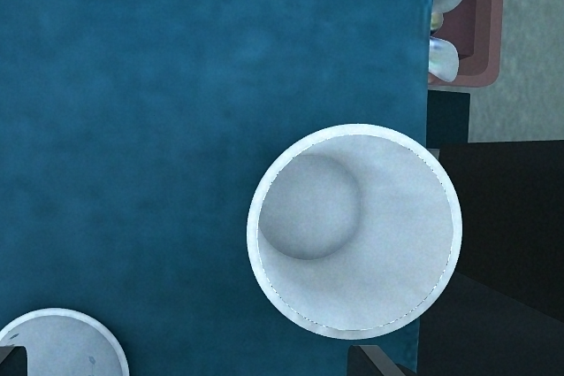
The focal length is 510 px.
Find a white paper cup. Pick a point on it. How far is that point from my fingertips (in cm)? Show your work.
Where the fingertips would meet: at (190, 370), depth: about 14.2 cm
White paper cup: at (377, 226), depth: about 23.2 cm
Forward = object depth - fingertip depth = 23.2 - 14.2 = 9.0 cm
Right of the fingertips: about 7.9 cm
Down from the fingertips: about -3.4 cm
Straight-line distance = sqrt(forward^2 + right^2 + down^2) = sqrt(9.0^2 + 7.9^2 + (-3.4)^2) = 12.4 cm
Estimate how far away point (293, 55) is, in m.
0.25
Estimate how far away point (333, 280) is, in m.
0.22
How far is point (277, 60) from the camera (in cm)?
25.1
